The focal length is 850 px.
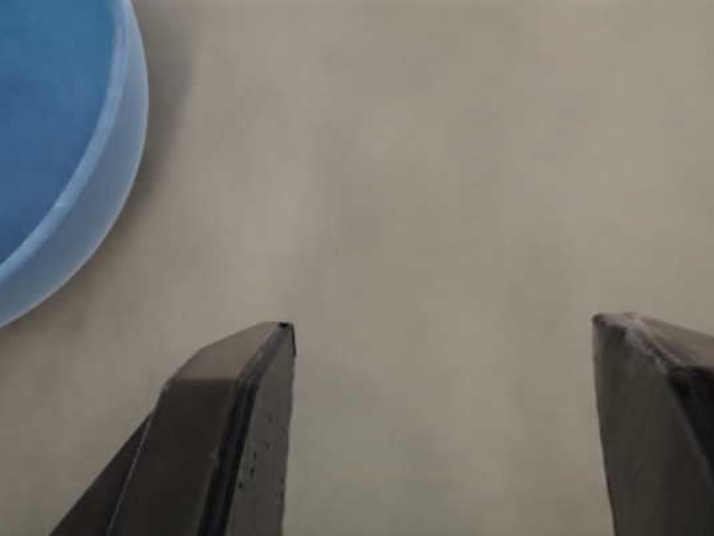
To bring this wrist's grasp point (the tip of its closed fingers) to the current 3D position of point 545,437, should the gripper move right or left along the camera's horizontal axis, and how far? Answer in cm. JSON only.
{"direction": "right", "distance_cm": 3.7}

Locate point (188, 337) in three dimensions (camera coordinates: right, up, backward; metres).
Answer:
(-0.045, -0.019, -0.229)

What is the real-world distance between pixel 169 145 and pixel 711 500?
207 millimetres

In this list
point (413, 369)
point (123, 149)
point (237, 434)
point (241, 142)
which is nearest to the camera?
point (237, 434)

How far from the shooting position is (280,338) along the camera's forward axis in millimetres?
96

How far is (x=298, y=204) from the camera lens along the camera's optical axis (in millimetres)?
234

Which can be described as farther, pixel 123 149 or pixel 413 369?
pixel 413 369

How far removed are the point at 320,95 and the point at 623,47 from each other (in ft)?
0.28

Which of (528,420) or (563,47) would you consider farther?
(563,47)

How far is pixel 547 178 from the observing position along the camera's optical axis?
223 millimetres

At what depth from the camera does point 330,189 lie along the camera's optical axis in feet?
0.77

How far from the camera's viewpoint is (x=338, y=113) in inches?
9.42

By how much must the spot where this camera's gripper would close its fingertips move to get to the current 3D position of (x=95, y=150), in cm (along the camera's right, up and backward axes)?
(-6.5, 3.6, -7.5)

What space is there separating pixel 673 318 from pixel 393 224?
7.5 cm

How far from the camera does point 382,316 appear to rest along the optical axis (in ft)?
0.72

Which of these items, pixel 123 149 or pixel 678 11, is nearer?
pixel 123 149

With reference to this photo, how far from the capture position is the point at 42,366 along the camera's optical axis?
234 mm

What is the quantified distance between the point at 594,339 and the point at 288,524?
0.13 meters

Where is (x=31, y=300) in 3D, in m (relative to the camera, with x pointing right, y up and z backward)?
(-0.075, -0.008, -0.199)

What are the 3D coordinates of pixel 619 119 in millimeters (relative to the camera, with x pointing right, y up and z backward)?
(70, 40, -224)

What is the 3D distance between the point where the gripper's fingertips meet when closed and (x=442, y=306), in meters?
0.11

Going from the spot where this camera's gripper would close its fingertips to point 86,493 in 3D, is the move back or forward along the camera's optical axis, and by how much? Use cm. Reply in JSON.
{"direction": "back", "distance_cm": 3.4}

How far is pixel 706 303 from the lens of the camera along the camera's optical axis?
207 mm

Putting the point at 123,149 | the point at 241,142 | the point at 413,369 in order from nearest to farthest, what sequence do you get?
the point at 123,149, the point at 413,369, the point at 241,142

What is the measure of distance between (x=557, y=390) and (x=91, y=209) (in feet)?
0.39

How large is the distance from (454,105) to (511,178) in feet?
0.09

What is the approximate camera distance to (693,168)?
0.712 feet
